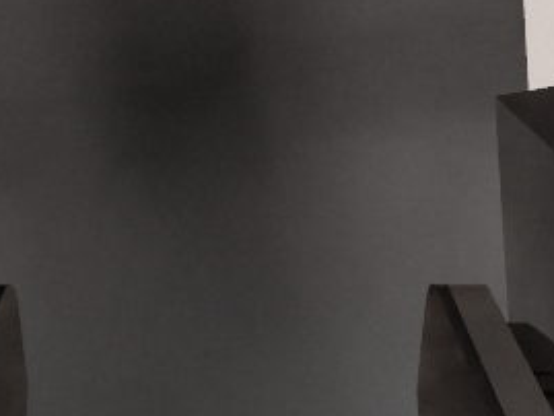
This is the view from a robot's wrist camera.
Is the spot at pixel (404, 414) nearer the camera than the spot at pixel (316, 110), or is it the reverse? Closer: the spot at pixel (316, 110)
Distance of the spot at pixel (13, 233) from the lens? Around 63.7 cm.
If I'm looking through this camera, how far away is the spot at pixel (97, 412)? Somewhere near 69.9 cm.
what is distance between the spot at pixel (13, 233) and the spot at pixel (447, 71) About 32.0 cm.
